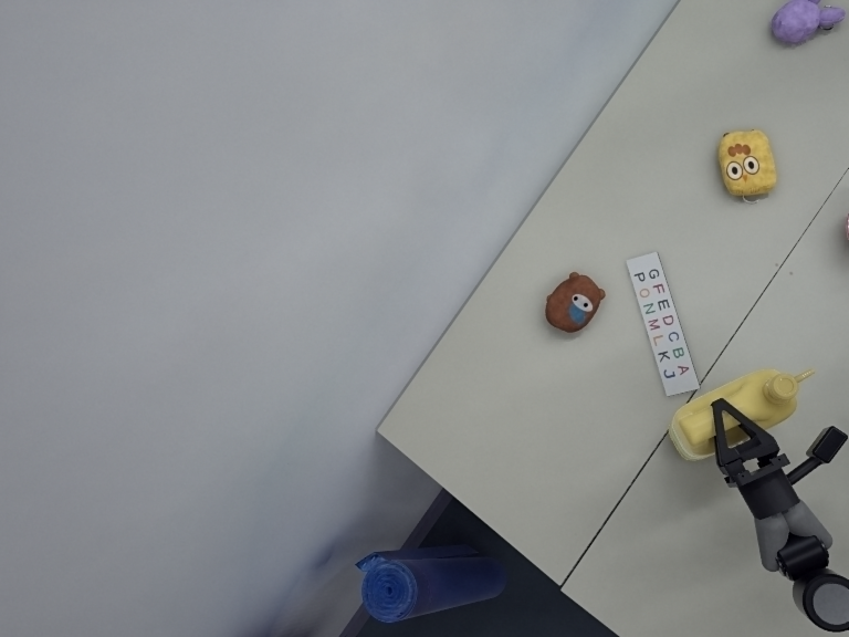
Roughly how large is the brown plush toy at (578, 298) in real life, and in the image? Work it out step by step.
Actual size ≈ 9.4 cm
Edges: (552, 325), (594, 283)
Apparent size = √((594 - 552)² + (325 - 283)²) = 59 px
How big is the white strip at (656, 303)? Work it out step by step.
Actual size ≈ 23.2 cm
Edges: (642, 255), (684, 392)
Apparent size = √((684 - 642)² + (392 - 255)²) = 143 px
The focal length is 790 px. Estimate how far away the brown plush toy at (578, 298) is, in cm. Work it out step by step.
Depth = focal length × actual size / apparent size = 790 × 9.4 / 59 = 125.9 cm
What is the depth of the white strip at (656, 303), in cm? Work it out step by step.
Depth = focal length × actual size / apparent size = 790 × 23.2 / 143 = 128.2 cm
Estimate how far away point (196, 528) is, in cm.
102.8
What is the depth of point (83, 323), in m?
0.67
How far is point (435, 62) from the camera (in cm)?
87.8
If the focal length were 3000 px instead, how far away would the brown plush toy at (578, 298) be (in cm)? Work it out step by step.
Depth = focal length × actual size / apparent size = 3000 × 9.4 / 59 = 478.0 cm
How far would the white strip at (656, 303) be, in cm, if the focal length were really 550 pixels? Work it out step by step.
Depth = focal length × actual size / apparent size = 550 × 23.2 / 143 = 89.2 cm
